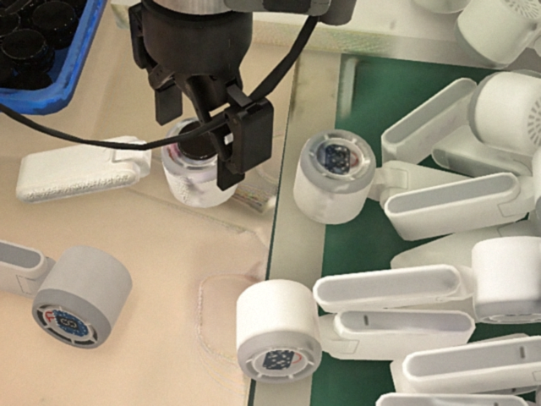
| the white fan at (60,183) range from camera (cm) | 88 |
| true distance the spot at (433,184) to the white gadget at (489,209) (cm) | 6 |
| Distance (the grey handheld fan at (89,292), the white fan at (60,183)) (cm) | 13 |
